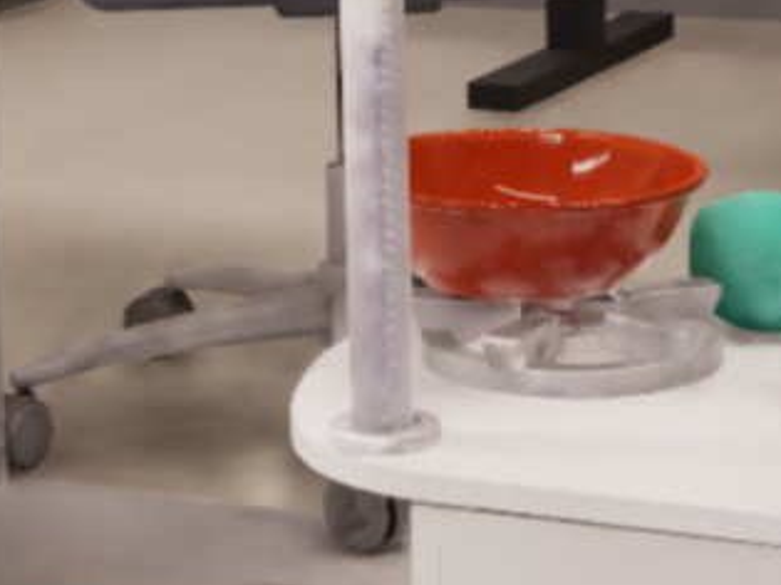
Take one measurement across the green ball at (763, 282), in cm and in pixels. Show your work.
Real span ~ 6.8 cm
Endpoints: (763, 188), (763, 334)
Span in the image = 334 - 188 = 146 px
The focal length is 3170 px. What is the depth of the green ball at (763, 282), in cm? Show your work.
Depth = focal length * real span / span in the image = 3170 * 6.8 / 146 = 147.6 cm
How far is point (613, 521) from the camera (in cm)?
118.6
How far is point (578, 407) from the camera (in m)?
1.296
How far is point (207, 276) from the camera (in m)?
2.968
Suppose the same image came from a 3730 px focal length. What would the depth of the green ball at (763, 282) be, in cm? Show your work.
Depth = focal length * real span / span in the image = 3730 * 6.8 / 146 = 173.7 cm
